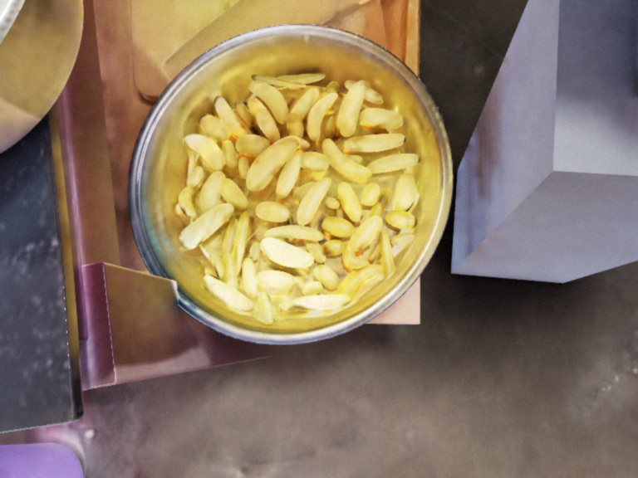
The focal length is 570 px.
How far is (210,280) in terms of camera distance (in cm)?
44.3

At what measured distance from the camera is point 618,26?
28.8 centimetres

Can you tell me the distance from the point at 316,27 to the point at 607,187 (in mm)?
267

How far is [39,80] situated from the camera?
278 millimetres

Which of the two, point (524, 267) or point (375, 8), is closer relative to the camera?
point (375, 8)

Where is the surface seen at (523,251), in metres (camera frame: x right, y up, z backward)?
(0.187, -0.011, -0.515)

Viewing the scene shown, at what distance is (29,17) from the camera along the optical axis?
9.79 inches

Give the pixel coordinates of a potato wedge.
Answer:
[406,182]

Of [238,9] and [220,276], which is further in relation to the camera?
[238,9]

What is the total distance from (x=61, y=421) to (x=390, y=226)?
10.91 inches

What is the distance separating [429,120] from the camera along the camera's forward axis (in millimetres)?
434

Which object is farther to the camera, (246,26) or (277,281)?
(246,26)

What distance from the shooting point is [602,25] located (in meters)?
0.289

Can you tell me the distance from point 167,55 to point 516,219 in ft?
1.198

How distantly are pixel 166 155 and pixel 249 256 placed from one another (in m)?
0.113

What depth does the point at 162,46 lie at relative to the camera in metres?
0.553

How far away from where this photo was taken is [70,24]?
288mm

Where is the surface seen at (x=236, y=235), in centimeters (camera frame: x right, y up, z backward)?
(-6.7, 0.3, -45.7)
